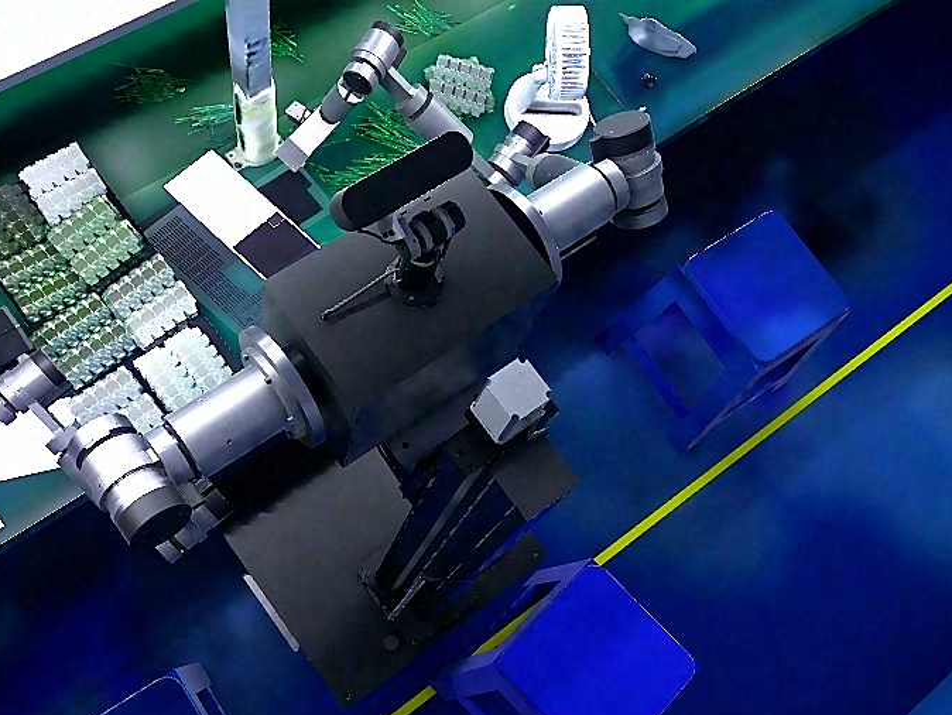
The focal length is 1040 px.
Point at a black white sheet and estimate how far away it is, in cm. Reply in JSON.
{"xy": [250, 242], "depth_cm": 174.0}
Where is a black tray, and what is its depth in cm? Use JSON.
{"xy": [149, 390], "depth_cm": 161.9}
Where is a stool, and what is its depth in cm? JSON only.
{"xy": [605, 639], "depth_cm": 191.9}
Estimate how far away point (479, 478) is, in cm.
123.2
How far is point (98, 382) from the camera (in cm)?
158.5
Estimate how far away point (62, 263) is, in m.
1.65
